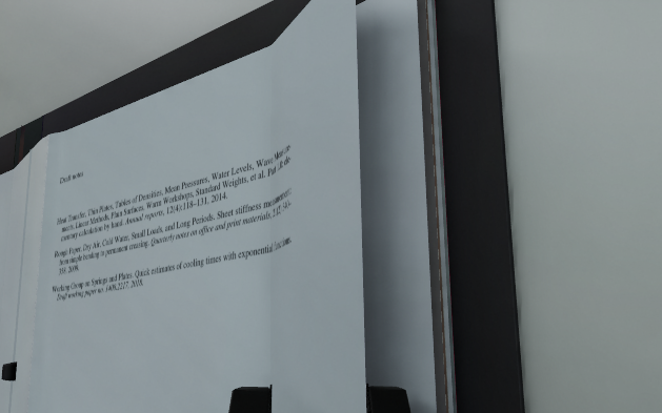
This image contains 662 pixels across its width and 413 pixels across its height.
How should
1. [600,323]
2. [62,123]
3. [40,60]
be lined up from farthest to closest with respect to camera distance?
1. [40,60]
2. [62,123]
3. [600,323]

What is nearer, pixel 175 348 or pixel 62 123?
pixel 175 348

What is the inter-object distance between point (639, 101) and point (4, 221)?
0.298 m

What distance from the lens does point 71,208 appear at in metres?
0.308

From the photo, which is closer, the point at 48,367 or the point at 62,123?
the point at 48,367

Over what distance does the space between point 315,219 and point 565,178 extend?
6.4 cm

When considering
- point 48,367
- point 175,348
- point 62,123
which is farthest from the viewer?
point 62,123

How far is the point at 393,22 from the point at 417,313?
79 mm

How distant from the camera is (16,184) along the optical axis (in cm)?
36.2

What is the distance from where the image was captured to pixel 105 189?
294 mm

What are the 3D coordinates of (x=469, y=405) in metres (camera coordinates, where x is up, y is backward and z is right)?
(-0.047, -0.185, 0.033)

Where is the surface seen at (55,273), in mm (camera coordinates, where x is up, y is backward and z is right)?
(-27, -306, -109)

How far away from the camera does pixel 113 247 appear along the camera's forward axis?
0.932 ft

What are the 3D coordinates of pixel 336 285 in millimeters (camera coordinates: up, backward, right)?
(-19, -189, 1)

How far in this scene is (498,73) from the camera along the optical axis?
19.7 centimetres

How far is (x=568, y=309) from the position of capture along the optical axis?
0.175m

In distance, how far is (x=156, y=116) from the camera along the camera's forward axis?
0.923 feet

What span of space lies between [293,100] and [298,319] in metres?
0.064

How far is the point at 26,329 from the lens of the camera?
1.019ft

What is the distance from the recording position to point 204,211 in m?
0.254

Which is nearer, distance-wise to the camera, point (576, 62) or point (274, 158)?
point (576, 62)

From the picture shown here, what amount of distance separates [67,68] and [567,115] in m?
0.253

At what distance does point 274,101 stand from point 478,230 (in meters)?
0.082
